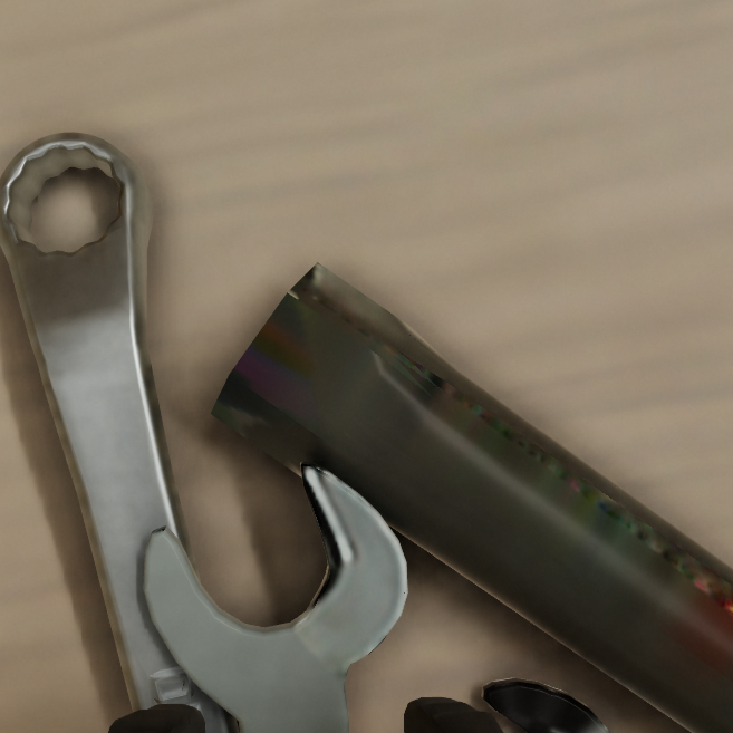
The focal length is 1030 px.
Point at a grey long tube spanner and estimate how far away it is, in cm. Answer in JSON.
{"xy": [693, 630], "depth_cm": 13.1}
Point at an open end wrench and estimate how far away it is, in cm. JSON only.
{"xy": [358, 594], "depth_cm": 13.5}
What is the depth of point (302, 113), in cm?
15.4
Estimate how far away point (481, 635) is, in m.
0.153
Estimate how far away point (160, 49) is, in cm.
15.4
